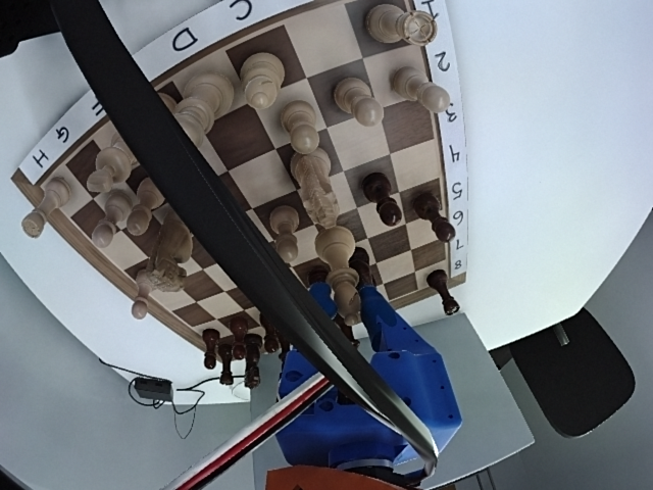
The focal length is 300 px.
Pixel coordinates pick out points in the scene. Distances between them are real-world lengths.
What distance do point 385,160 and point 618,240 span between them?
2.168ft

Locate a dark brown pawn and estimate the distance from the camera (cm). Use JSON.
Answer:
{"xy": [237, 329], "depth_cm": 32.4}

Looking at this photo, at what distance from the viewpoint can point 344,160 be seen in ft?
0.729

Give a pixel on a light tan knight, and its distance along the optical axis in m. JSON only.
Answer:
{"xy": [162, 265], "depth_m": 0.179}

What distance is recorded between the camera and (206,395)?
1.774ft

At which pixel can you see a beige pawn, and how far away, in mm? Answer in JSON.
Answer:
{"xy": [154, 197], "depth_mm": 192}

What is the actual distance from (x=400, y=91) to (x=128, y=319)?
40.3cm

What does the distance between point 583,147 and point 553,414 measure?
3.085ft

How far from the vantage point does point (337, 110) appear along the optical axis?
19.3 cm

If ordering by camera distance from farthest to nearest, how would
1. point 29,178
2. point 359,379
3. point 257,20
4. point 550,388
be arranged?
point 550,388 → point 29,178 → point 257,20 → point 359,379

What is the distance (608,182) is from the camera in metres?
0.310

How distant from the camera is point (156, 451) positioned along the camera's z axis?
484 millimetres

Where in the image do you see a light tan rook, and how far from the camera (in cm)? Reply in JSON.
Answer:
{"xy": [56, 193], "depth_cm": 16.7}

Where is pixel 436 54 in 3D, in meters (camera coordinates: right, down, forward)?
(0.077, -0.133, 0.169)

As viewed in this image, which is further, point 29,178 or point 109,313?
point 109,313

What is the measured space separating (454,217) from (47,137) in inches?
14.76

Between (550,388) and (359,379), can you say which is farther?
(550,388)

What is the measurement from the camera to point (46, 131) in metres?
0.154

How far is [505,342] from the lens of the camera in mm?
650

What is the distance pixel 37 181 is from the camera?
168 millimetres

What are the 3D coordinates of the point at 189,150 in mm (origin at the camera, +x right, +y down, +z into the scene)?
(-9, -6, 18)
